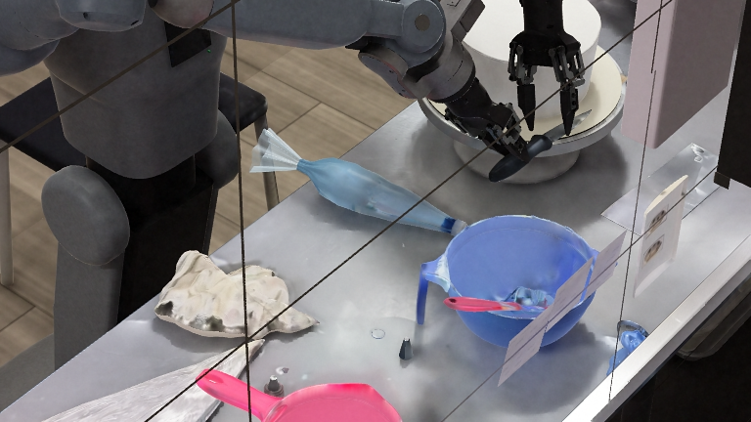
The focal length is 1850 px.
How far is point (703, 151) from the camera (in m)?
2.669
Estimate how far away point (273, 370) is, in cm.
232.5
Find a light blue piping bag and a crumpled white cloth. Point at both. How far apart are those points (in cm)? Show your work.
Light blue piping bag: at (339, 184), depth ~ 252.3 cm
Crumpled white cloth: at (198, 313), depth ~ 235.2 cm
Offset across the image ~ 24.2 cm
Depth offset = 252.3 - 235.2 = 17.1 cm
Straight-line distance = sqrt(offset across the image**2 + depth offset**2) = sqrt(24.2**2 + 17.1**2) = 29.6 cm
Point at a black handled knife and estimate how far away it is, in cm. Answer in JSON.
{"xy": [544, 141], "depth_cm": 234.2}
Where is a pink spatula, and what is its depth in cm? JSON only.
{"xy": [527, 301], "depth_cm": 234.5}
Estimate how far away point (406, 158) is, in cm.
265.1
